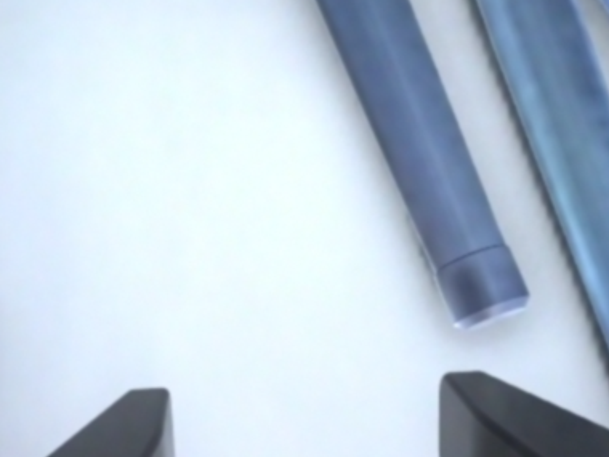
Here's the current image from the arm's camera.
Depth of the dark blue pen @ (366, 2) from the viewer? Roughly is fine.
About 19 centimeters
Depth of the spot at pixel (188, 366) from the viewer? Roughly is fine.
About 18 centimeters
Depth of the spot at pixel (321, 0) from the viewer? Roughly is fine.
About 19 centimeters
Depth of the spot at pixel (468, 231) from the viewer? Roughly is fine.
About 18 centimeters
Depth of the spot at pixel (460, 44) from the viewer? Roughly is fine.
About 20 centimeters
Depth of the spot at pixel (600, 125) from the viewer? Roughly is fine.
About 18 centimeters
